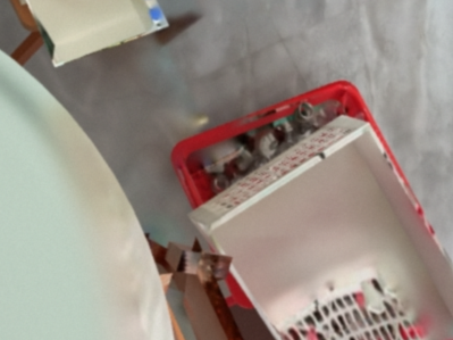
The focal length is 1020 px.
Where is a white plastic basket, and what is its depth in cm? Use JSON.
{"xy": [394, 279], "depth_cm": 162.3}
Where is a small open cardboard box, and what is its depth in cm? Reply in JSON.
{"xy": [74, 19], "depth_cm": 115.4}
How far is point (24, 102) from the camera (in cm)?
64.0
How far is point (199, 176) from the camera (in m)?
1.642
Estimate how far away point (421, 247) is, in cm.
157.3
